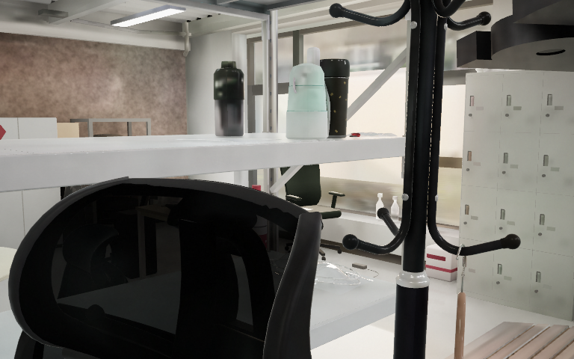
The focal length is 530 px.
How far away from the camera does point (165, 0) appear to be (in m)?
1.53

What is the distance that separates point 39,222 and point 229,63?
1.03 metres

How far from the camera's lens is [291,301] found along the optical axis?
28.5 centimetres

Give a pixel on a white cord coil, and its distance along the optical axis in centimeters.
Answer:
(328, 280), 149.7 centimeters

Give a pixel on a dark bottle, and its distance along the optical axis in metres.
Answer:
(229, 126), 1.444 metres

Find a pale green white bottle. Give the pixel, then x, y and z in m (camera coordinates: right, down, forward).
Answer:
(301,98), at (0.034, -0.188, 1.228)

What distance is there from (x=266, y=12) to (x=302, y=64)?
2.088 ft

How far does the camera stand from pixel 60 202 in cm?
48.4

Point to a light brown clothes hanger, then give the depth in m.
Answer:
(462, 300), 0.757 m

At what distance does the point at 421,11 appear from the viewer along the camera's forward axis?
0.75 metres

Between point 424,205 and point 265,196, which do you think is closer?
point 265,196

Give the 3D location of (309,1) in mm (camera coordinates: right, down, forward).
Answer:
(71, -554, 1657)

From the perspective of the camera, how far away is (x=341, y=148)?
4.064 ft

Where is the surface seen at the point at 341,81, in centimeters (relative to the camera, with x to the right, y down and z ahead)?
(13.3, -24.1, 130.2)

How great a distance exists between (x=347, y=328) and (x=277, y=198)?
39.17 inches

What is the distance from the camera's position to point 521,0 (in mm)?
50

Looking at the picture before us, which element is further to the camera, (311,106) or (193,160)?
(311,106)

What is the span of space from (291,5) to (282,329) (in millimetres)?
1576

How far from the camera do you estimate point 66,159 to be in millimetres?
797

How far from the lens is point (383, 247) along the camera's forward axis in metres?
0.75

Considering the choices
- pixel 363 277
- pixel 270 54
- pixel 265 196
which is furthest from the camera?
pixel 270 54
